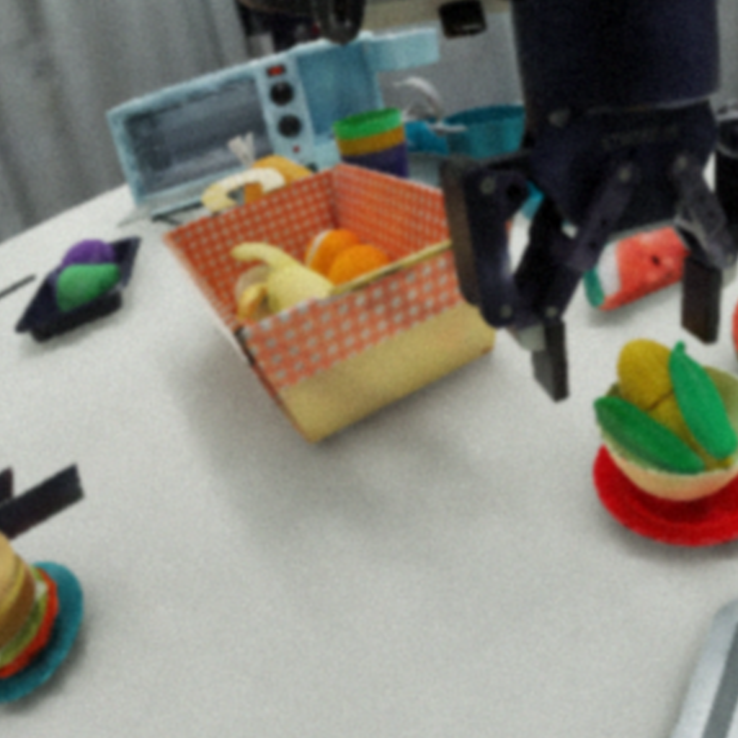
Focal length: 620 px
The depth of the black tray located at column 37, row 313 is 0.698 m.
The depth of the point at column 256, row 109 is 1.063 m.
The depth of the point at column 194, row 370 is 0.503 m.
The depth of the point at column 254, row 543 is 0.322 m.
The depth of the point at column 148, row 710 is 0.244 m.
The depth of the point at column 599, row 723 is 0.191 m.
